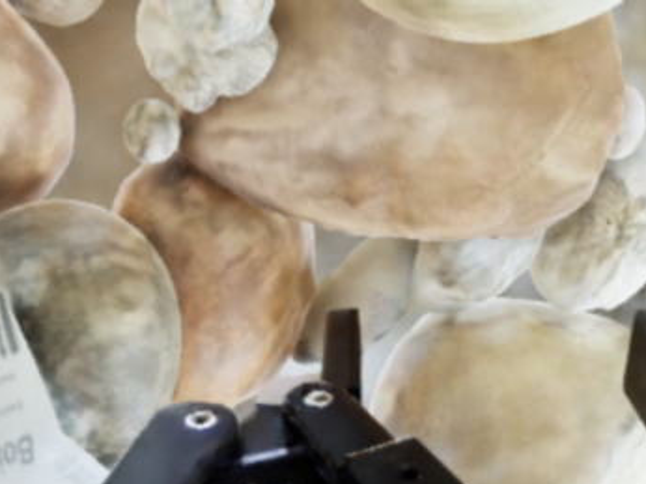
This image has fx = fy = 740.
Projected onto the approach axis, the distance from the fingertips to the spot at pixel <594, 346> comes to 3.2 cm.
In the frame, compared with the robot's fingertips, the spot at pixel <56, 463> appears lower.
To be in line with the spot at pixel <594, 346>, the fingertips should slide 3.6 cm to the right.
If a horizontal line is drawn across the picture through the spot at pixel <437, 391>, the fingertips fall above it.
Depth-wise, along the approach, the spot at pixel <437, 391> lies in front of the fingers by 2.6 cm.
